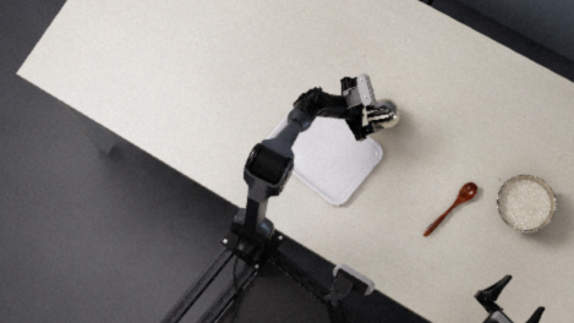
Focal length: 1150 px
**Given the point at (471, 283) and the point at (28, 96), return the one closer to the camera.**
Comparing how far the point at (471, 283) and the point at (28, 96) are from the camera, the nearer is the point at (471, 283).

**Estimate the camera's range to the point at (304, 96).**
The point at (304, 96) appears at a camera distance of 2.68 m.

**Not the pixel distance, the real one: how far is the point at (115, 114) from the dark red wooden spoon @ (470, 187)?**
The direct distance between the point at (115, 114) and the dark red wooden spoon @ (470, 187) works out to 0.93 m.

**How far is the point at (28, 96) away from the point at (247, 32)?**
The direct distance between the point at (28, 96) and the point at (247, 32) works out to 1.11 m.

**Measure the point at (304, 96) to the point at (371, 223), straight line.**
The real-world distance between the point at (304, 96) and the point at (371, 223) is approximately 0.40 m.

**What's the z-distance of the point at (247, 32) from the camera?**
Looking through the camera, the point at (247, 32) is about 3.03 m away.

**Please tell me the depth of the dark red wooden spoon @ (470, 187) as seen from the camera.**
The z-distance from the camera to the dark red wooden spoon @ (470, 187) is 2.86 m.

**Is the separation between the point at (233, 173) and the camera under 2 m?**
No

